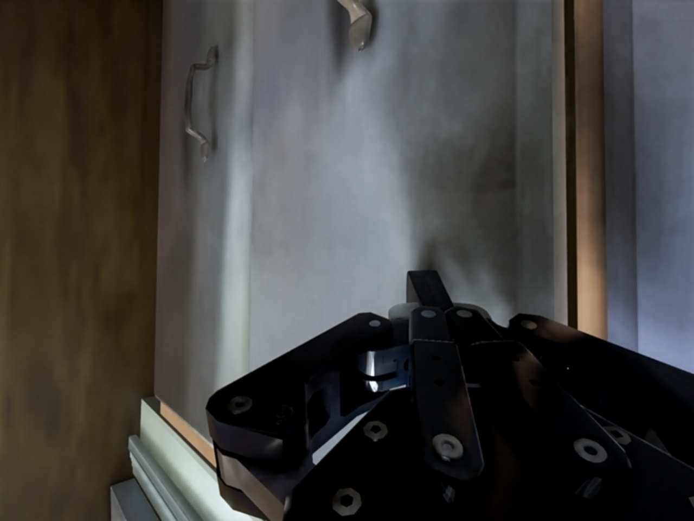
Question: The spot at pixel (x=180, y=259): left or right of the hand?
Answer: Left.

Question: The spot at pixel (x=587, y=16): left or right of the hand?
Answer: Right.

Question: If the hand keeps moving straight where it points, how far until the fingertips are level with the spot at pixel (x=587, y=16)?
Answer: 4 centimeters.

Question: how far is the spot at pixel (x=180, y=259) in front of gripper along the direction its pointing
Answer: 30 centimeters.

Question: wrist view, how much up or down to line the jaws with the spot at pixel (x=587, y=16)?
Answer: Up 11 centimeters.

Question: whats the distance gripper tips -> the spot at pixel (x=438, y=197)
Answer: 4 centimeters.

